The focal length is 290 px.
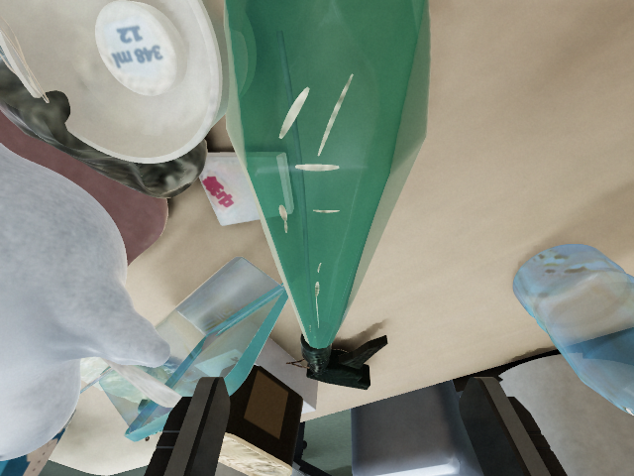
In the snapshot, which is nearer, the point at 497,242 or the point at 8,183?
the point at 8,183

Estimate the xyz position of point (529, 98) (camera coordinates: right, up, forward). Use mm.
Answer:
(119, 78, 161)

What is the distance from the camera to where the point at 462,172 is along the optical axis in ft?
0.619

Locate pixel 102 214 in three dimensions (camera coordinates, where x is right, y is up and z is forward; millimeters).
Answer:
(-119, 13, 161)

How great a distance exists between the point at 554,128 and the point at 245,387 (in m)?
0.296

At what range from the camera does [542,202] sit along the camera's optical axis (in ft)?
0.645

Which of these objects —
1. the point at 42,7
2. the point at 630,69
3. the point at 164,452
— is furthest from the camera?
the point at 630,69

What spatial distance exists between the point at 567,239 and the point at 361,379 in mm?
216

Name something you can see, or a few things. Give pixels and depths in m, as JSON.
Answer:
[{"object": "green spray bottle", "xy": [306, 96], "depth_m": 0.094}]

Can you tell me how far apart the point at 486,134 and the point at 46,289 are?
0.239 metres

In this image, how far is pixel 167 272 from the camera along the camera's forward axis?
264mm

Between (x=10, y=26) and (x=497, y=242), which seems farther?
(x=497, y=242)

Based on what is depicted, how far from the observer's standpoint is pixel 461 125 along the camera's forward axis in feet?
0.565

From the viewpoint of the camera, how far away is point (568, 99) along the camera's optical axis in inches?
6.31

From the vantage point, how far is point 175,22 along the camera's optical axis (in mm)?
110

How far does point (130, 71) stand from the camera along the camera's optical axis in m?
0.113

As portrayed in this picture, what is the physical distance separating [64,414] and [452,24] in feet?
0.912

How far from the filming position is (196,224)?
0.755ft
